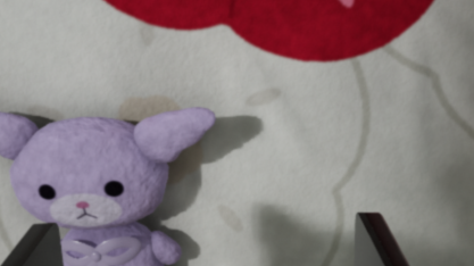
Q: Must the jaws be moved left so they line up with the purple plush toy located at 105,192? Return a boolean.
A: True
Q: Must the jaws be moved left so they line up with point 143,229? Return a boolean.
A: True
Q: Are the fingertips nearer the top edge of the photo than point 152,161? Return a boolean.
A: False
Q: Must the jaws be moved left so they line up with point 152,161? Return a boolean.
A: True
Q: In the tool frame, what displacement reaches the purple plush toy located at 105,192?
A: 4.8 cm left, then 1.3 cm down, then 5.5 cm forward
